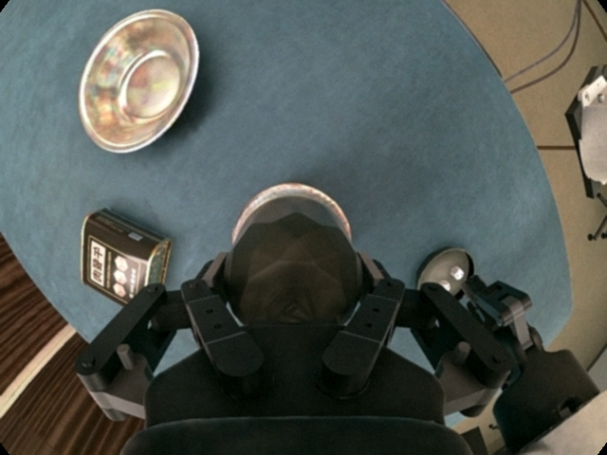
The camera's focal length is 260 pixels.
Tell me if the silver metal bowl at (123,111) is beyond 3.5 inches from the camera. Yes
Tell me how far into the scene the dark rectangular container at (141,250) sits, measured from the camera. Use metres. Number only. 0.205
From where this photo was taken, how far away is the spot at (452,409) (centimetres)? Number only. 5.4
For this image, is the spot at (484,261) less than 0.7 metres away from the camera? Yes
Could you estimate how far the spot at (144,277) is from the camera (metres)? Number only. 0.209
